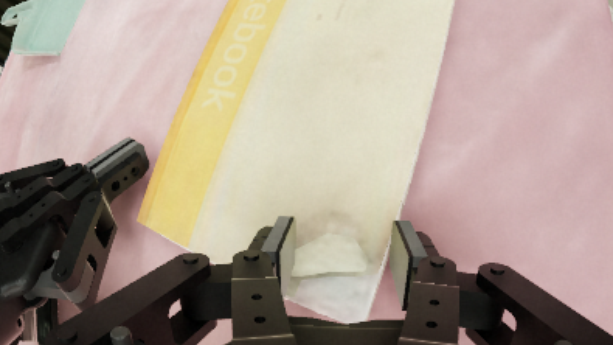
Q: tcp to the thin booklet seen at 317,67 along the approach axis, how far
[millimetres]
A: Approx. 57 millimetres.
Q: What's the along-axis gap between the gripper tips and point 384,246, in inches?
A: Around 0.2 inches to go.
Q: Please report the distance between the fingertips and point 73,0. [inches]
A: approx 17.3 inches
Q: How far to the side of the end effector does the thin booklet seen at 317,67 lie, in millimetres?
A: It's 14 millimetres left.
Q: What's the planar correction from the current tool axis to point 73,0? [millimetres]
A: Go 332 millimetres left and 182 millimetres up.
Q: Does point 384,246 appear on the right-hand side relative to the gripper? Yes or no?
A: Yes.
